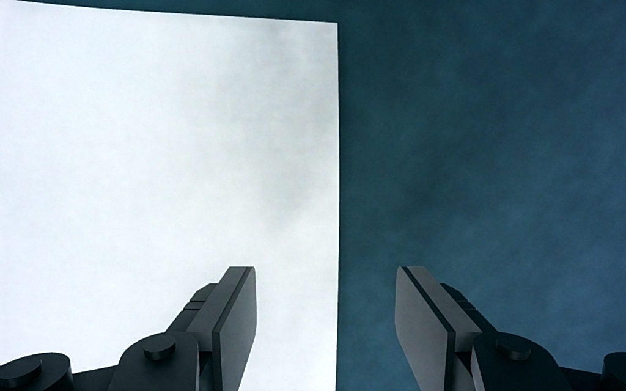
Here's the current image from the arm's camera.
The side-to-side move that centers the gripper on the surface at (507, 286) is 8 cm right.
The off-center distance of the surface at (583, 216) from the gripper centerline is 10 cm right.
The lateral shift required before the jaws line up with the surface at (151, 298) is 7 cm left.
The camera sees the surface at (583, 216) at a depth of 14 cm.
